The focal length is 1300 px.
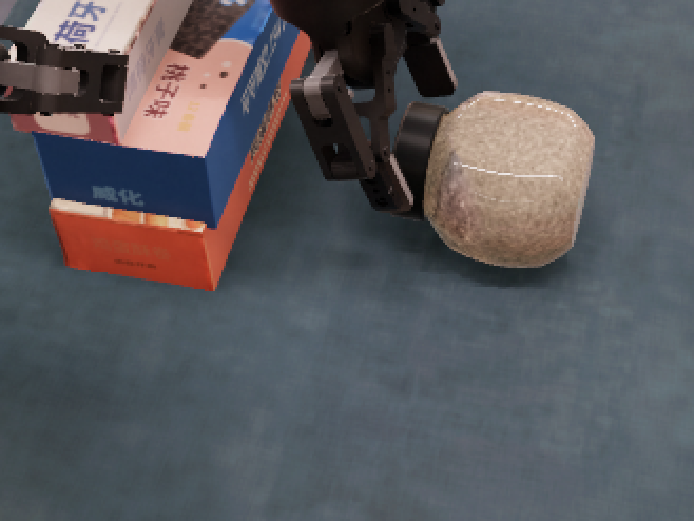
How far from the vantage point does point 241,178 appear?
2.410ft

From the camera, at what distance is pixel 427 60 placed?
72.5 cm

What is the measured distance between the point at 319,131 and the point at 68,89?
171 millimetres

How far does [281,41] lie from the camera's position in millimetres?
750

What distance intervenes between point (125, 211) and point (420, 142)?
16.3 cm

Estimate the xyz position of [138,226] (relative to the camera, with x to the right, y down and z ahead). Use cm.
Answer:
(-11.2, -1.8, 68.9)

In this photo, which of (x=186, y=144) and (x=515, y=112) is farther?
(x=515, y=112)

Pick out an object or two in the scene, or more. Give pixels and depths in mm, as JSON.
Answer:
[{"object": "blue cookie box", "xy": [243, 58], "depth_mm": 690}]

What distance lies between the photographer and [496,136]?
687 millimetres

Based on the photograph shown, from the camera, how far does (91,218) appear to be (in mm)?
693

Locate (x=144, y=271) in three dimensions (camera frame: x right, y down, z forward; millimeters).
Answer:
(-113, 6, 718)

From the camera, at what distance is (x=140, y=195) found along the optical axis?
67.9cm

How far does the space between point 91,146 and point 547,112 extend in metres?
0.242

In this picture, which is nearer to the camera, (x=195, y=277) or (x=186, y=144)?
(x=186, y=144)

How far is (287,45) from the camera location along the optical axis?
76.5 centimetres

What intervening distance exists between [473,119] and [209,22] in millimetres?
155

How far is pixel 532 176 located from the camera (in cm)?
66.8

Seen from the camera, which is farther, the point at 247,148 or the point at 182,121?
the point at 247,148
